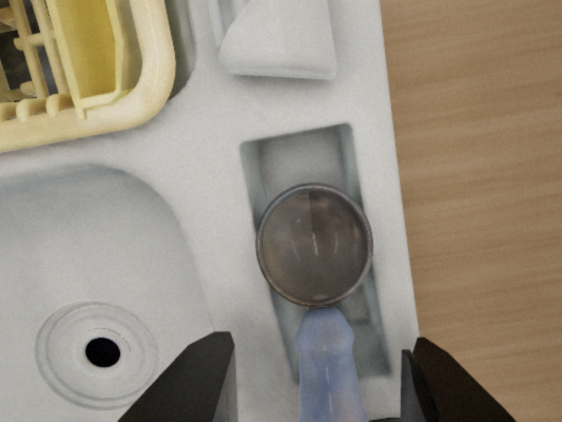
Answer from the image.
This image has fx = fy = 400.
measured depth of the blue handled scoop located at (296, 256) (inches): 5.6
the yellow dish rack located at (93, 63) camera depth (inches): 5.0
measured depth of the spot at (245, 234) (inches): 5.1
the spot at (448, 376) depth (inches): 3.2
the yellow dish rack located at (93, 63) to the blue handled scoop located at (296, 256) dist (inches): 3.5
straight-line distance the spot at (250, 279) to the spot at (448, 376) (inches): 2.7
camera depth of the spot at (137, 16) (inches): 4.3
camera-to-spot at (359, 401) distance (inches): 4.9
